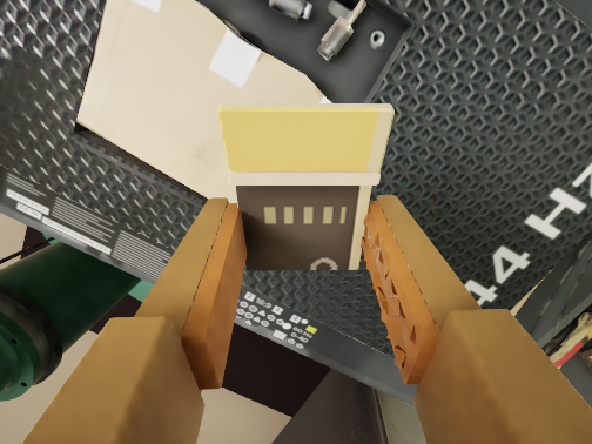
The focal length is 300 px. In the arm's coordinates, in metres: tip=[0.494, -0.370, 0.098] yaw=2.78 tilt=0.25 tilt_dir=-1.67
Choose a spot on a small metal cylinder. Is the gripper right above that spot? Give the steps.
Small metal cylinder: at (282, 5)
Spot straight below the gripper: (310, 166)
Error right in the picture ≈ -0.011 m
Error up in the picture ≈ 0.066 m
Picture right, in the arm's axes = (cos(yaw), sin(yaw)) = (cos(2.78), sin(2.78)) = (-0.935, 0.354)
Picture up, in the arm's axes = (-sin(yaw), cos(yaw)) = (-0.354, -0.935)
Move = error right × picture right + error up × picture up = -0.011 × (-0.935, 0.354) + 0.066 × (-0.354, -0.935) = (-0.013, -0.066) m
Goal = tip + move = (0.494, -0.370) + (-0.013, -0.066) = (0.481, -0.436) m
Distance to move = √((-0.013)² + (-0.066)²) = 0.067 m
Lined up (within 0.02 m)? 0.067 ≥ 0.02, so no
